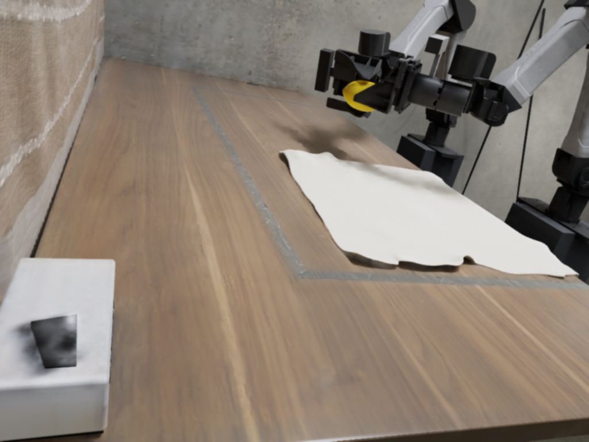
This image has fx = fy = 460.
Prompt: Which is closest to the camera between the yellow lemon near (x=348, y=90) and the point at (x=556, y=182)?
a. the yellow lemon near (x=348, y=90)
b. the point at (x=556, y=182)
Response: a

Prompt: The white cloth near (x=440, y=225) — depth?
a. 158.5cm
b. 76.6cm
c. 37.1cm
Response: b

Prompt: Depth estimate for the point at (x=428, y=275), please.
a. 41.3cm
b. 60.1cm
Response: b

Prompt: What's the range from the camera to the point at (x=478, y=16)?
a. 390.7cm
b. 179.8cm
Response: b

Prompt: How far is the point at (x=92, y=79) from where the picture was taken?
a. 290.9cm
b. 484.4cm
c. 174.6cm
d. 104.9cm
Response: d

